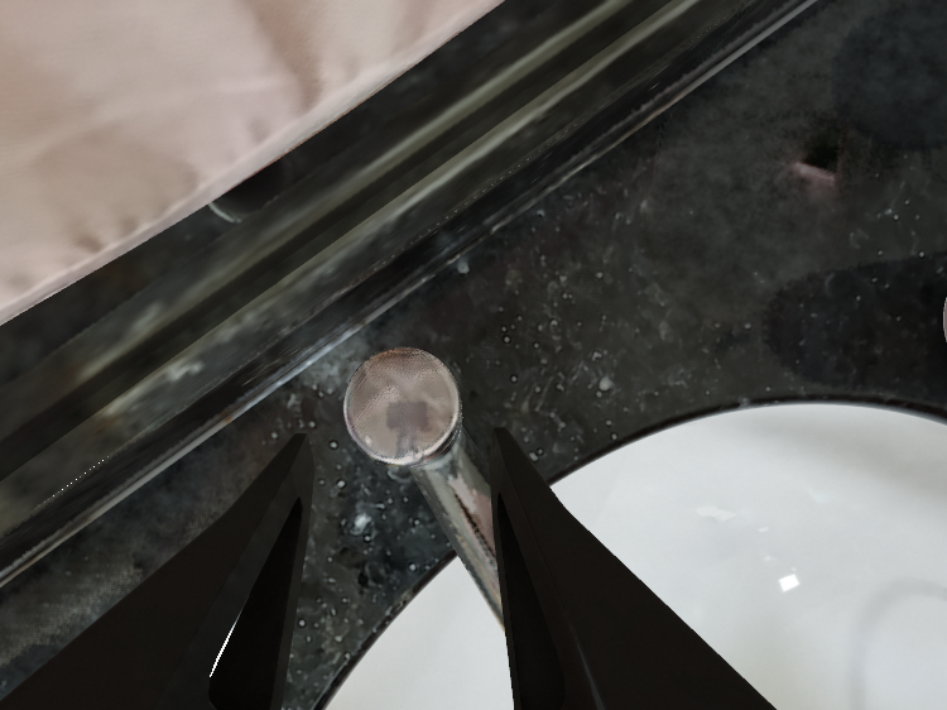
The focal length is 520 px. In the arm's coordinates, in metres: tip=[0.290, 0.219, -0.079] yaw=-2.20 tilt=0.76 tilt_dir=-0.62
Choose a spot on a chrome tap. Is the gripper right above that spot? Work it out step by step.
Chrome tap: at (403, 409)
Where the gripper would land: (401, 445)
Gap right in the image ≈ -0.001 m
Gap up in the image ≈ 0.009 m
Image right, in the arm's axes = (cos(yaw), sin(yaw)) = (cos(-2.20), sin(-2.20)) = (-0.589, -0.808)
Image up, in the arm's axes = (-sin(yaw), cos(yaw)) = (0.808, -0.589)
Move = gap right * image right + gap up * image up = -0.001 * (-0.589, -0.808) + 0.009 * (0.808, -0.589) = (0.008, -0.004) m
Target = tip + move = (0.290, 0.219) + (0.008, -0.004) = (0.298, 0.215) m
Distance to move = sqrt(0.008^2 + (-0.004)^2) = 0.009 m
Lined up (within 0.02 m)? 0.009 < 0.02, so yes
